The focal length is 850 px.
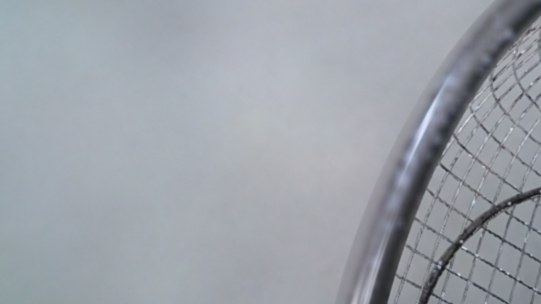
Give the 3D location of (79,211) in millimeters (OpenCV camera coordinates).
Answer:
(-44, 14, 202)

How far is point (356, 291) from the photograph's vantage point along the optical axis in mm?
109

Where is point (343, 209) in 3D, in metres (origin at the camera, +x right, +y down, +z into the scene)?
(0.020, 0.016, 0.233)

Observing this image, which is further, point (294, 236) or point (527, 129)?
point (527, 129)

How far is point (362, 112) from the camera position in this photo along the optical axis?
0.783 feet

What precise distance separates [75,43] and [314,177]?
0.232 feet

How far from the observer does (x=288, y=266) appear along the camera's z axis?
0.224m

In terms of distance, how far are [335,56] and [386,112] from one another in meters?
0.022

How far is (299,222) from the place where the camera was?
8.92 inches

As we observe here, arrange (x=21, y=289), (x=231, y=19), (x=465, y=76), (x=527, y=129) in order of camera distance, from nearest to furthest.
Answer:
(x=465, y=76) < (x=21, y=289) < (x=231, y=19) < (x=527, y=129)

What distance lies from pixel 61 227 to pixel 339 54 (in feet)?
0.291

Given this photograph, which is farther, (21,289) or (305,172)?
(305,172)

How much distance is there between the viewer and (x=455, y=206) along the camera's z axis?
0.250 metres

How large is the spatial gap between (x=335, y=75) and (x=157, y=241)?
6.8cm

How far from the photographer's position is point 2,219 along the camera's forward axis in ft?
0.637

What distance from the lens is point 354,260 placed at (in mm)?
111

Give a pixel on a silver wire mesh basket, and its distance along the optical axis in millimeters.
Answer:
[414,162], 114 millimeters

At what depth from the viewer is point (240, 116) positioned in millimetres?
222
